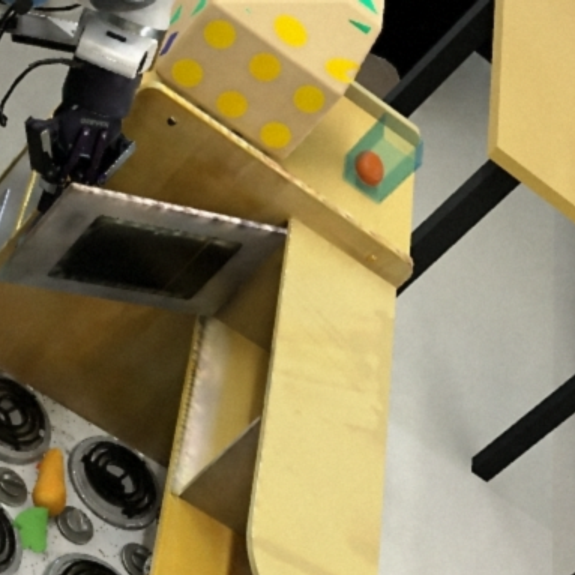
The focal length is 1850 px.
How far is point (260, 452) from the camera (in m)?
1.822
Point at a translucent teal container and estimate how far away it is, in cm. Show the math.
Position in the image: (382, 164)
Opposite edges: (355, 188), (411, 129)
Apparent size = sqrt((411 - 355)**2 + (188 - 129)**2) = 81 px
Physical size ~ 9.7 cm
Distance from the camera = focal length * physical size / apparent size = 1850 * 9.7 / 81 = 221.5 cm
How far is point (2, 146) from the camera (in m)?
3.535
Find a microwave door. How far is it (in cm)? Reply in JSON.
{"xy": [90, 240], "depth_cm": 198.3}
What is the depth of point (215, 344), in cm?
218.4
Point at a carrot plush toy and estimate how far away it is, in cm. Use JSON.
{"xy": [33, 526], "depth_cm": 216.4}
